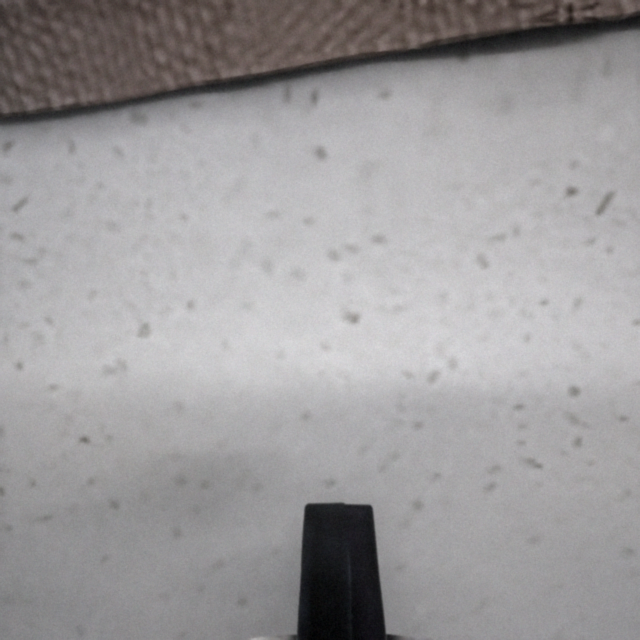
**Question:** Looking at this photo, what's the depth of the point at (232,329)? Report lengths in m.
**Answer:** 0.159

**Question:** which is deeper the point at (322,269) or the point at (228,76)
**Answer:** point at (322,269)

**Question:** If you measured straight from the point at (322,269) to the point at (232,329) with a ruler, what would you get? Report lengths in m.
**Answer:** 0.024

